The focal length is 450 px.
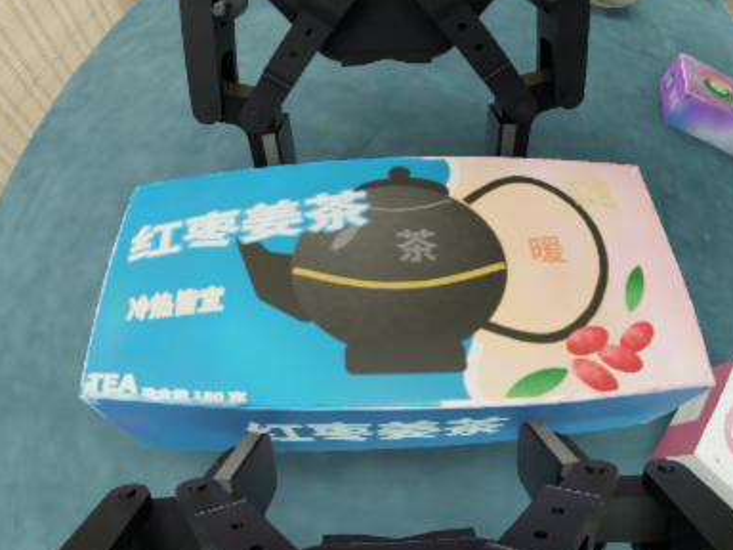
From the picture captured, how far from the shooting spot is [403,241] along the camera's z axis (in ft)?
0.470

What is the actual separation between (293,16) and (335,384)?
0.119m

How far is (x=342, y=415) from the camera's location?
122 mm

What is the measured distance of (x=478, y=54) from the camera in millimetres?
133

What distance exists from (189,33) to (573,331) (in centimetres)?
16.1

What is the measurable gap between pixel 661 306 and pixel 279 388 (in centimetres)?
12.4

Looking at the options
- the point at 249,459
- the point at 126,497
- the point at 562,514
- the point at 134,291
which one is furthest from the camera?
the point at 134,291

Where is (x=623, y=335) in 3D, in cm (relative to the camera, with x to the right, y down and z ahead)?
(7.9, 1.8, 12.1)

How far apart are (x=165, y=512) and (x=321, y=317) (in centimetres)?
7.0

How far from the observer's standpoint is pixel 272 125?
0.536 ft

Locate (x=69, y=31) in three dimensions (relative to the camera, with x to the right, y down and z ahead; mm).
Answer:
(-577, -471, 643)

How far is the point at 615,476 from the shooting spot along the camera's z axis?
0.283 ft

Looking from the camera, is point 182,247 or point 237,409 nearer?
point 237,409

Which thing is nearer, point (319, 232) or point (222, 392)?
point (222, 392)

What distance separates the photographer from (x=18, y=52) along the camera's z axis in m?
0.567

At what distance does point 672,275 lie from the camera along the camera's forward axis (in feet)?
0.428

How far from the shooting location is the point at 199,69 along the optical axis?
143 mm
